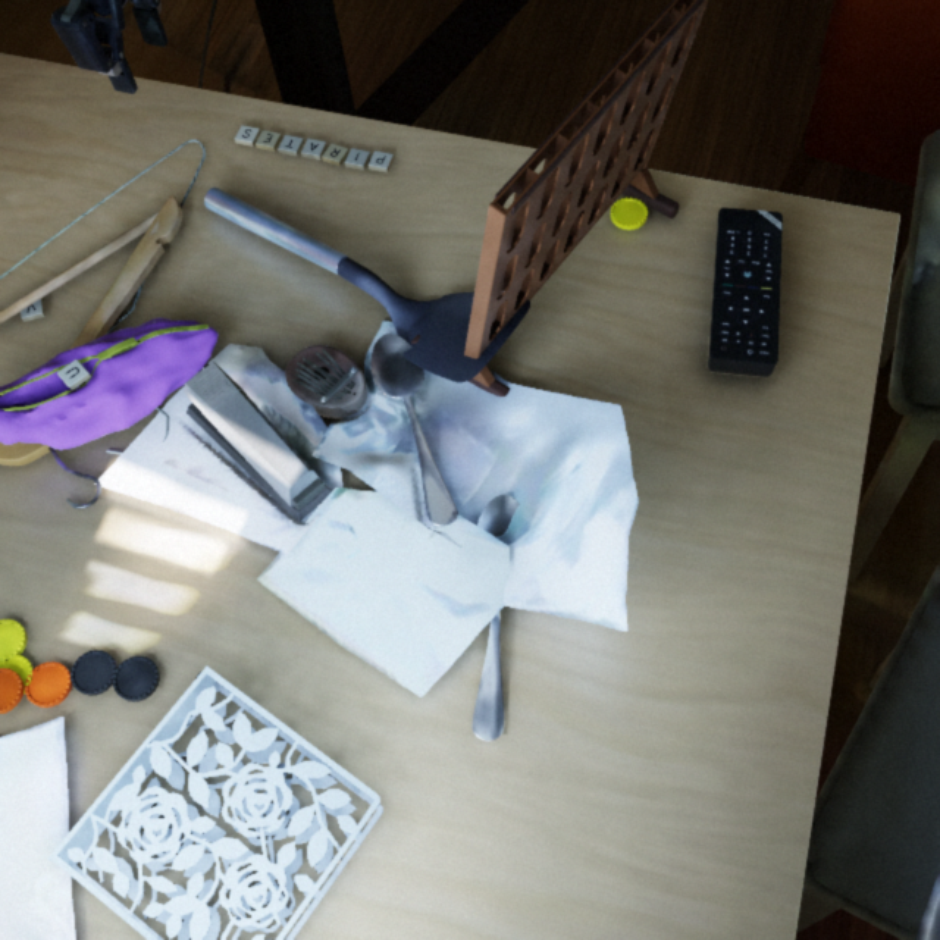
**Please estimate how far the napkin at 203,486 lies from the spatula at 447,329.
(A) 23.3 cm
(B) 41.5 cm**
A

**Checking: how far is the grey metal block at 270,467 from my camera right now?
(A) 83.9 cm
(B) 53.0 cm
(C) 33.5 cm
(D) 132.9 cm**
A

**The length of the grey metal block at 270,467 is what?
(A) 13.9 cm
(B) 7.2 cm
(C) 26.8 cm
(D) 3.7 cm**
A

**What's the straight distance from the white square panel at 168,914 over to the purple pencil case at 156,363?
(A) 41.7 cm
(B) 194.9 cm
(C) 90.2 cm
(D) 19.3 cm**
A

